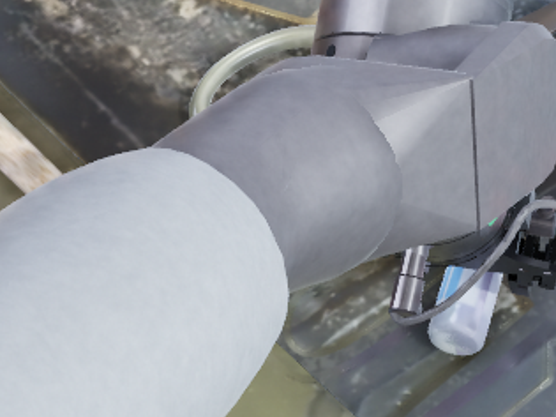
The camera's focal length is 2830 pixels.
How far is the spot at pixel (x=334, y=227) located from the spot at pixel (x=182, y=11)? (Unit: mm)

508mm

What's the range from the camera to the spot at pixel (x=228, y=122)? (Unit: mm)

877mm

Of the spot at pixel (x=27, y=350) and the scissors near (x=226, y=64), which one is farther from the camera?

the scissors near (x=226, y=64)

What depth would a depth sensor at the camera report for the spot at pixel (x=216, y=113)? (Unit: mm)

885mm

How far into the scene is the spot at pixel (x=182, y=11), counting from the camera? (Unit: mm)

1378mm

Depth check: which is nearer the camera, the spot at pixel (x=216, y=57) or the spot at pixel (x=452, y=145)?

the spot at pixel (x=452, y=145)

